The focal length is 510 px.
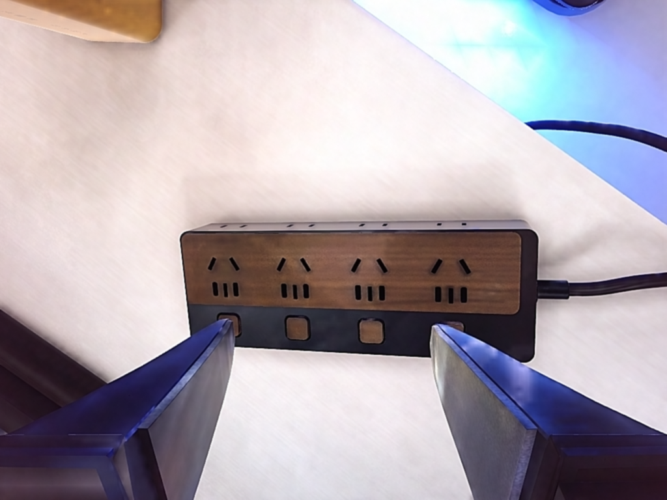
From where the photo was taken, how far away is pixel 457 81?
266 millimetres

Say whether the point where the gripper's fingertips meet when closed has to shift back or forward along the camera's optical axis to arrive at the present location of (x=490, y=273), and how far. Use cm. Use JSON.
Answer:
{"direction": "forward", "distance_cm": 8.2}

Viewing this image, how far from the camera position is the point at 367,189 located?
0.29 metres

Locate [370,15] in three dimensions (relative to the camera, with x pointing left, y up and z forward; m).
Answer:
(-0.020, 0.125, 0.270)

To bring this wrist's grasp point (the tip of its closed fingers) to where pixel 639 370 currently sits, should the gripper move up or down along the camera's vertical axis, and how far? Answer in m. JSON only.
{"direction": "down", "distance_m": 0.040}

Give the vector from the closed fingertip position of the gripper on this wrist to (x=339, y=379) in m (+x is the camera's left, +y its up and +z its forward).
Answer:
(-0.003, -0.057, 0.150)

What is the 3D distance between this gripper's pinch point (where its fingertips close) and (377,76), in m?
0.16

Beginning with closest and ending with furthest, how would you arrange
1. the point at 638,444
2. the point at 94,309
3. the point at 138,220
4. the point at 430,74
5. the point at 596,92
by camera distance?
1. the point at 638,444
2. the point at 430,74
3. the point at 138,220
4. the point at 94,309
5. the point at 596,92

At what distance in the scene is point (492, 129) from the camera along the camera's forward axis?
0.27 metres

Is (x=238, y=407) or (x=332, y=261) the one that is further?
(x=238, y=407)

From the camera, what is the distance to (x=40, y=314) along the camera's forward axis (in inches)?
14.41

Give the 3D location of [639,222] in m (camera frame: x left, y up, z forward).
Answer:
(-0.156, 0.014, 0.259)

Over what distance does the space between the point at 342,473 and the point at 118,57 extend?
298 millimetres

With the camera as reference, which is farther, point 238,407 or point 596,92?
point 596,92

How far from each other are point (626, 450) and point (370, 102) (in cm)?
22.4

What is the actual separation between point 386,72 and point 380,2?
79.2 cm

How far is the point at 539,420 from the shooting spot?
0.331 feet

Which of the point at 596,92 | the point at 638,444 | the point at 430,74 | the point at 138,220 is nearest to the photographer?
the point at 638,444

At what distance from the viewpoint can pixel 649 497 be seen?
90mm

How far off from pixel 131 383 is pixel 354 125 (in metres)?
0.20

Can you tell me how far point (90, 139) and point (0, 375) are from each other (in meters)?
0.17

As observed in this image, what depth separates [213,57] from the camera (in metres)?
0.30

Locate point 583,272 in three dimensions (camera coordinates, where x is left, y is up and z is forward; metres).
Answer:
(-0.133, -0.012, 0.270)

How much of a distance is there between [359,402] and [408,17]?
0.85 meters

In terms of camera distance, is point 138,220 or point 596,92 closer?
point 138,220

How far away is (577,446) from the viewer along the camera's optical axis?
9.2cm

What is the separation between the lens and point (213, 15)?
29.0 cm
